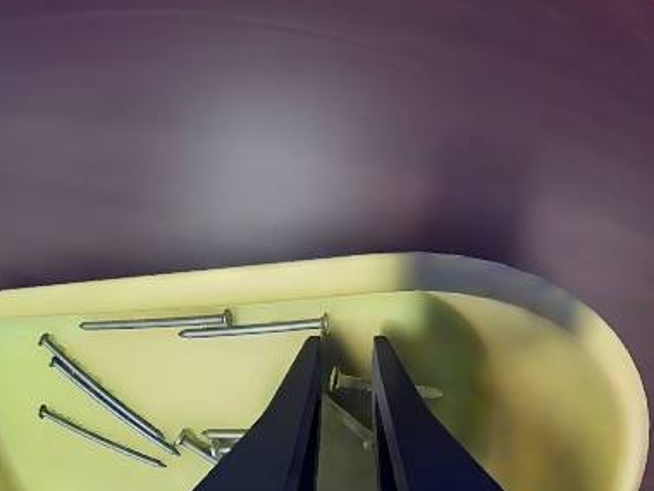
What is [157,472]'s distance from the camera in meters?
0.120

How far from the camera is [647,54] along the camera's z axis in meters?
0.102

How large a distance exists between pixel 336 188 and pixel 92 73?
10.2 cm

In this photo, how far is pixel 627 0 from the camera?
100mm

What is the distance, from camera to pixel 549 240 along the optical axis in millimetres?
110

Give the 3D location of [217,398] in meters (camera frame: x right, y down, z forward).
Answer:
(-0.036, 0.050, 0.115)

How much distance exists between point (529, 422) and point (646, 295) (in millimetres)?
78

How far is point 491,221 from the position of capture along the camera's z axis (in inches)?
4.36

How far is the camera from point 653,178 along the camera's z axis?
4.16 inches

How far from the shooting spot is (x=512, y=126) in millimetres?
108

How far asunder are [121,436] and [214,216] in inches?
3.65

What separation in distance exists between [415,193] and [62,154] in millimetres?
126

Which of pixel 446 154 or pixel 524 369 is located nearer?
pixel 524 369

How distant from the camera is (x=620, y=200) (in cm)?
10.7

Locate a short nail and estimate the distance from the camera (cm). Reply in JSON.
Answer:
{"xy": [365, 433], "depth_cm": 10.9}

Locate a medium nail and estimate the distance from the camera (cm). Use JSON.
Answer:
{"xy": [243, 329], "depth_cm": 10.9}

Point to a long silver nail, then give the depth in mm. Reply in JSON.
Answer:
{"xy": [64, 371], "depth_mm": 114}

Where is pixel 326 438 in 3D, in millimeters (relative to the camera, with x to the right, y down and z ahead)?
(-1, 63, 115)

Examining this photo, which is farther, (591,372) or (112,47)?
(112,47)
